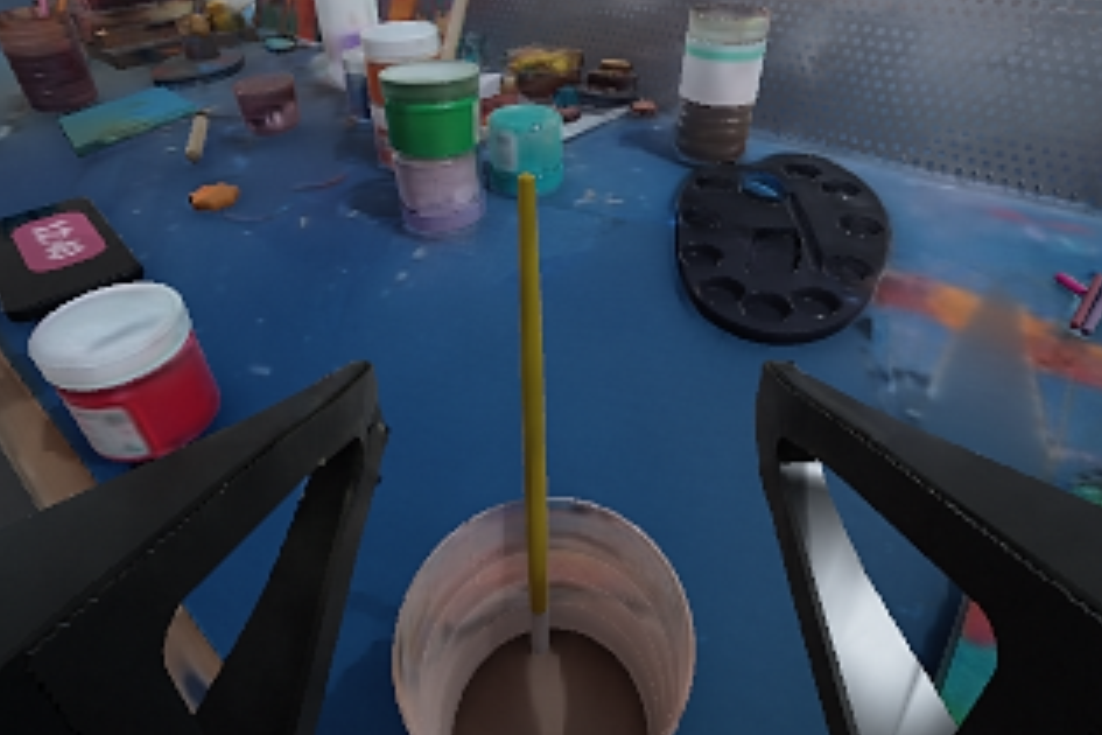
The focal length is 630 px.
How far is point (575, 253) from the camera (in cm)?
42.4
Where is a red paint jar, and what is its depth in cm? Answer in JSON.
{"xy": [166, 400], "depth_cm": 27.0}
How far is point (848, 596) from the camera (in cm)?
8.9
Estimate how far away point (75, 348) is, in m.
0.253
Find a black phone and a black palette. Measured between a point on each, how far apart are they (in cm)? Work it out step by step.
Black phone: pixel (75, 232), depth ~ 43.7 cm
Black palette: pixel (809, 243), depth ~ 41.9 cm
Difference in the image plane ~ 50.6 cm
Depth difference = 43.7 - 41.9 = 1.8 cm
Straight-line distance = sqrt(difference in the image plane**2 + depth difference**2) = sqrt(50.6**2 + 1.8**2) = 50.6 cm
